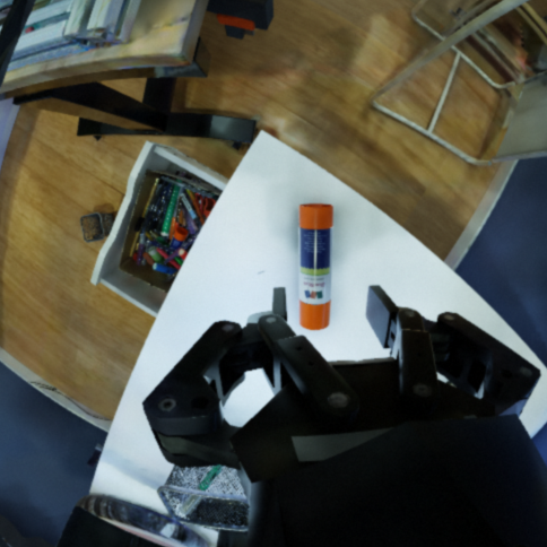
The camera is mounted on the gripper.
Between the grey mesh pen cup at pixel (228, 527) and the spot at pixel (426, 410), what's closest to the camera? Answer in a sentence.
It's the spot at pixel (426, 410).
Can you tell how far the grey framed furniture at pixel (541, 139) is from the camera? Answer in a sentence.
I'd say 501 mm.
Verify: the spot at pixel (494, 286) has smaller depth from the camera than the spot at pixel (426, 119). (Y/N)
Y
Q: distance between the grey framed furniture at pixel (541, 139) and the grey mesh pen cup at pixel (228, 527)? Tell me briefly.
1095 mm or so.
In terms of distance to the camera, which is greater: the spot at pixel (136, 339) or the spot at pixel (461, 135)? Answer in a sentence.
The spot at pixel (136, 339), it's more distant.
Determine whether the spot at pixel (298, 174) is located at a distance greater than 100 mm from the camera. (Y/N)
Y
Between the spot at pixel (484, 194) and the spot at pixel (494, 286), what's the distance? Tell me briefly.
Straight line: 434 mm.
